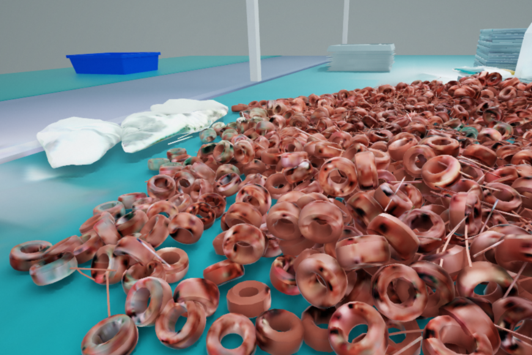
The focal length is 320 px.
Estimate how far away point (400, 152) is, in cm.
29.0
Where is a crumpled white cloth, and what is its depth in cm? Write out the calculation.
Position in the image: (185, 119)
Edge pixels: (42, 147), (226, 114)
Apparent size = √((226 - 42)² + (147 - 114)²) = 187 px
Real size ≈ 29.2 cm
Distance = focal length · real size / apparent size = 320 · 29.2 / 187 = 50.0 cm
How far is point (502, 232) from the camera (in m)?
0.173
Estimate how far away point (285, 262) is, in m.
0.212
